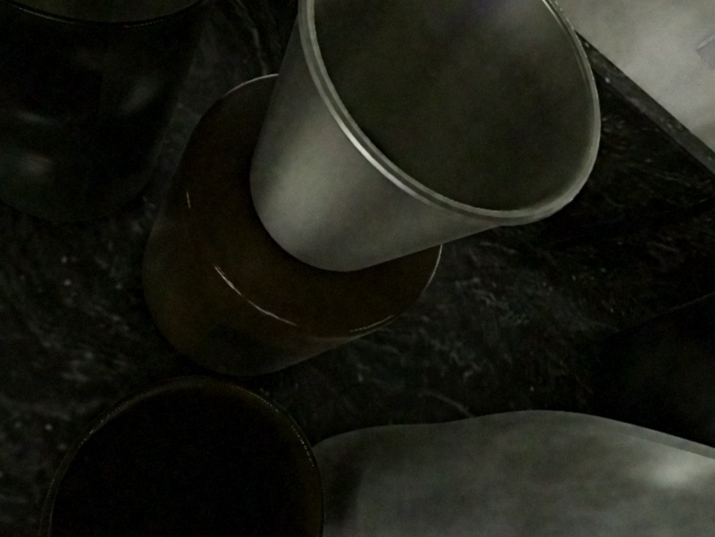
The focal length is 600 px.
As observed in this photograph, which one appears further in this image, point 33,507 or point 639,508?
point 33,507

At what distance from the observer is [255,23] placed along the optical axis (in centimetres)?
36.9

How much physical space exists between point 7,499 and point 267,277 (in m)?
0.153

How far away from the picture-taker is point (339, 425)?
0.319 meters

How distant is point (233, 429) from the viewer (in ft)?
0.904

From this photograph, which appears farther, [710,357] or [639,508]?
[710,357]

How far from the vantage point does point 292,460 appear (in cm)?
23.2

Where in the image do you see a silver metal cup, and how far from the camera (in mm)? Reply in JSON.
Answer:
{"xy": [435, 147], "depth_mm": 215}

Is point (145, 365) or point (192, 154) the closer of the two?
point (192, 154)

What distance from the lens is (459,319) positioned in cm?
37.3

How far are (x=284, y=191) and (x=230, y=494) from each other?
0.171 metres

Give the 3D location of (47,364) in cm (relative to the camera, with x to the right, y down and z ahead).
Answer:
(-13.9, 4.3, 26.6)

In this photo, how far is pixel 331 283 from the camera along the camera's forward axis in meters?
0.212

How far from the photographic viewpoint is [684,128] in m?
0.359

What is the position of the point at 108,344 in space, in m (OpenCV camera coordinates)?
(-0.117, 0.036, 0.279)

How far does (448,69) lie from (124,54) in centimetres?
10.1

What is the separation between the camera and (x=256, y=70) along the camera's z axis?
14.15 inches

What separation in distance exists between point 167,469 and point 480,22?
225mm
